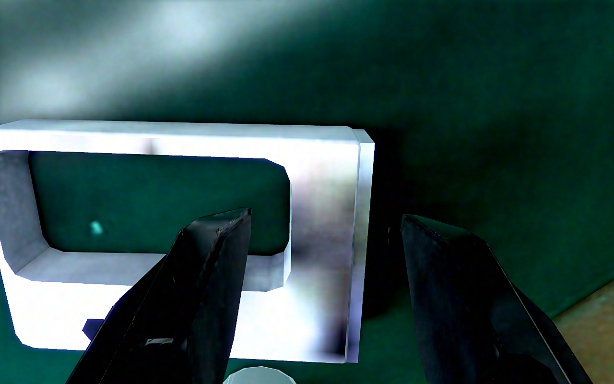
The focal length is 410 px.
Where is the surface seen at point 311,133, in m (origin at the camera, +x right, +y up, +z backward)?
(0.001, 0.015, -0.106)

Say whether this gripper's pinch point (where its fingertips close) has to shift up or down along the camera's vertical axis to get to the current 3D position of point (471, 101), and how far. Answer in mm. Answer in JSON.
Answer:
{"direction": "up", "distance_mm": 32}

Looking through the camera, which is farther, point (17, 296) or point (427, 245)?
point (17, 296)

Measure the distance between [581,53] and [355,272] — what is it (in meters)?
0.09

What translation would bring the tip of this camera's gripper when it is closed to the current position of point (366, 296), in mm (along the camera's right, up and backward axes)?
(15, -28, -31)

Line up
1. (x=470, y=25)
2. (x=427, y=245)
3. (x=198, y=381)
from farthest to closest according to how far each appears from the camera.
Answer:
(x=470, y=25) > (x=427, y=245) > (x=198, y=381)

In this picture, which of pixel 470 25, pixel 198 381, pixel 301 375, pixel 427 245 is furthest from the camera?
pixel 301 375

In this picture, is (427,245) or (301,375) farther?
(301,375)

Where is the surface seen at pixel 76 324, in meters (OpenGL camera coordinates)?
(-0.067, -0.038, -0.119)

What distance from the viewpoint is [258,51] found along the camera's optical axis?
0.367 ft

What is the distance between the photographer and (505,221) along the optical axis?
0.421 ft

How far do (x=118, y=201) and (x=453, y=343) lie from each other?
0.336 ft

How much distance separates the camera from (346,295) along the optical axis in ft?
0.37

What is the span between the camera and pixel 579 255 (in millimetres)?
132

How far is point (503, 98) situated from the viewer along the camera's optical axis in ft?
0.38

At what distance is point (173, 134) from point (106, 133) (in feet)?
0.05

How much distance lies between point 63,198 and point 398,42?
10.8 cm

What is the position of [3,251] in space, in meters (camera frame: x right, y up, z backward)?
(-0.083, -0.016, -0.113)

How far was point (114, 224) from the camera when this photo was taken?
128 millimetres

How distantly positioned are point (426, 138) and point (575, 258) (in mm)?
65

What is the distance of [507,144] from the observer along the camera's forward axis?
121mm

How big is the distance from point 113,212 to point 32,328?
40 millimetres

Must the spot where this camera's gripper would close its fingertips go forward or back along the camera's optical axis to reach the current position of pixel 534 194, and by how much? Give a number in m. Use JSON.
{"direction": "forward", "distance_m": 0.020}

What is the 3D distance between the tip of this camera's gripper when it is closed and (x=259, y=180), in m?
0.03

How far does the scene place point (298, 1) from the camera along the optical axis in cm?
10.8

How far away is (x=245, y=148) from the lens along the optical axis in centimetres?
10.0

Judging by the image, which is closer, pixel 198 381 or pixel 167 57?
pixel 198 381
